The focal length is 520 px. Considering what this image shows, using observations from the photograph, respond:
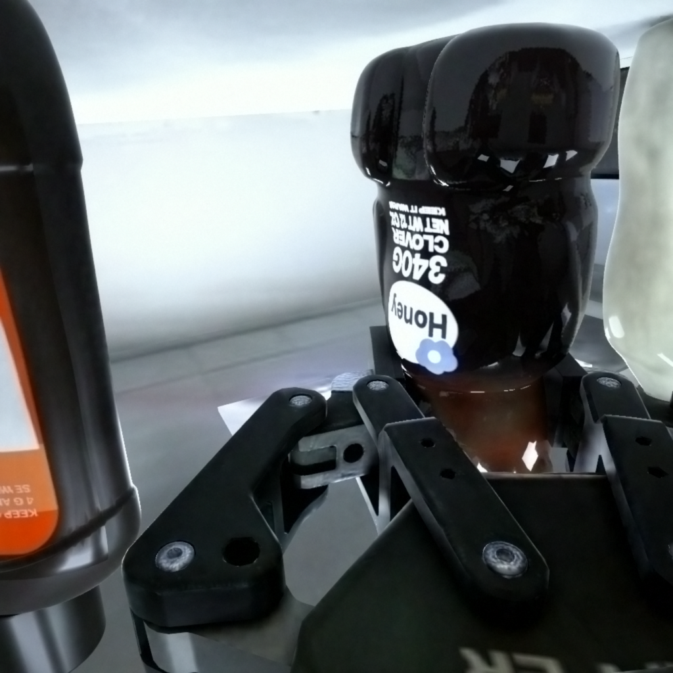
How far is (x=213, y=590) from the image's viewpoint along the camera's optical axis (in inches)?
2.93

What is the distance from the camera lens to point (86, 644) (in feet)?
0.46

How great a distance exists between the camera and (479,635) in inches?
2.65

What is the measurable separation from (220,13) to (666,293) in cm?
17.6

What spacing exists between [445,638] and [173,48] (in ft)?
0.56

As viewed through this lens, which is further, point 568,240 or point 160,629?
point 568,240

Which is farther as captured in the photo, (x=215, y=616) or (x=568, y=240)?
(x=568, y=240)

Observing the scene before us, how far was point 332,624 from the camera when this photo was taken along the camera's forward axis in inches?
2.77

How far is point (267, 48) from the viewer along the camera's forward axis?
0.561 ft

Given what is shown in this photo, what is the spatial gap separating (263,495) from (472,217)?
0.07m

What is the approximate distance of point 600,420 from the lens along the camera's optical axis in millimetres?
103

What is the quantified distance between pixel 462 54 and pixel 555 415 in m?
0.09

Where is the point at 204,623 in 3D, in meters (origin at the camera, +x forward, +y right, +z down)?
(0.077, -0.019, 0.042)

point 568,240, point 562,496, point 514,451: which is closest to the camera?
point 562,496

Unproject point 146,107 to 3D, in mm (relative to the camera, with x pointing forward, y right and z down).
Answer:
(315, -115, -138)

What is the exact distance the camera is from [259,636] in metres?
0.07

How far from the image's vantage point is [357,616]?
7.1 cm
